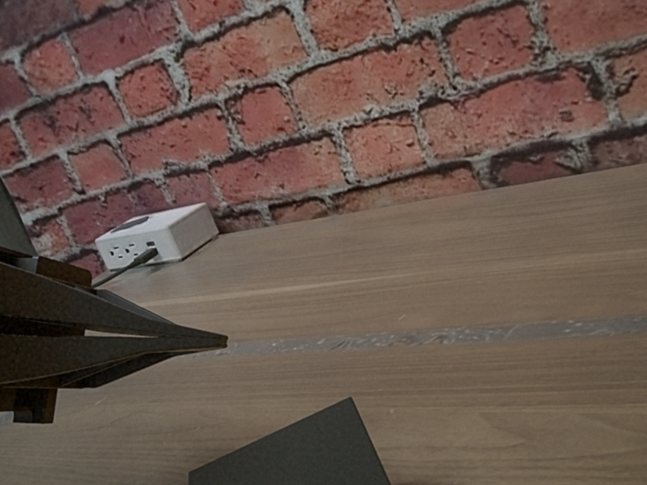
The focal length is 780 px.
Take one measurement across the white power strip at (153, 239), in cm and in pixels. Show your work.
Actual span ≈ 15.5 cm
Edges: (99, 251), (216, 227)
Span in the image = √((216 - 99)² + (251 - 227)²) = 119 px
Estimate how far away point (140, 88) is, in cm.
93.4
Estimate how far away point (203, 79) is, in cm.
88.7
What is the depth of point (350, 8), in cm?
76.1
